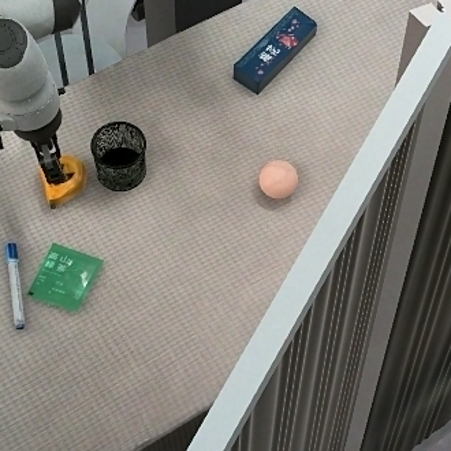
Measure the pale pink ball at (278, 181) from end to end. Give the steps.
Real span ≈ 6.1 cm
Edges: (278, 160), (278, 198)
Apparent span = 198 − 160 = 38 px
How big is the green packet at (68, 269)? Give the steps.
Real span ≈ 9.3 cm
Edges: (52, 303), (78, 251)
Apparent span = √((78 − 52)² + (303 − 251)²) = 58 px
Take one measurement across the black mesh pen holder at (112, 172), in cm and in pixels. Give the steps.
Real span ≈ 7.9 cm
Edges: (92, 156), (144, 156)
Apparent span = 144 − 92 = 52 px
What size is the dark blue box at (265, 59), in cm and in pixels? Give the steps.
Real span ≈ 16.8 cm
Edges: (241, 84), (308, 17)
Apparent span = √((308 − 241)² + (84 − 17)²) = 95 px
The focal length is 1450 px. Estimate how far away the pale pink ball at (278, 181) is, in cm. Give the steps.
Distance from the camera = focal length × real span / apparent span = 1450 × 6.1 / 38 = 232.8 cm
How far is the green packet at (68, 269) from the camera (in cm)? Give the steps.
Distance from the camera = focal length × real span / apparent span = 1450 × 9.3 / 58 = 232.5 cm
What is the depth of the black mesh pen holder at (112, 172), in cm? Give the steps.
Distance from the camera = focal length × real span / apparent span = 1450 × 7.9 / 52 = 220.3 cm
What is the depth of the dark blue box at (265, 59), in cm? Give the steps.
Distance from the camera = focal length × real span / apparent span = 1450 × 16.8 / 95 = 256.4 cm
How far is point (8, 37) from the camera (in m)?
1.943
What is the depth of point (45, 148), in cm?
213.0
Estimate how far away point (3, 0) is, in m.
2.007
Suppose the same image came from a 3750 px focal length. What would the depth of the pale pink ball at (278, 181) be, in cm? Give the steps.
Distance from the camera = focal length × real span / apparent span = 3750 × 6.1 / 38 = 602.0 cm
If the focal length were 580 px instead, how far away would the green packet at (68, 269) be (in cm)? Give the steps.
Distance from the camera = focal length × real span / apparent span = 580 × 9.3 / 58 = 93.0 cm
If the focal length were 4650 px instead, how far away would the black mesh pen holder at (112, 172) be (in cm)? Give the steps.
Distance from the camera = focal length × real span / apparent span = 4650 × 7.9 / 52 = 706.4 cm
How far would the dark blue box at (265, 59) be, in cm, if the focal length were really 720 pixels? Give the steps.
Distance from the camera = focal length × real span / apparent span = 720 × 16.8 / 95 = 127.3 cm
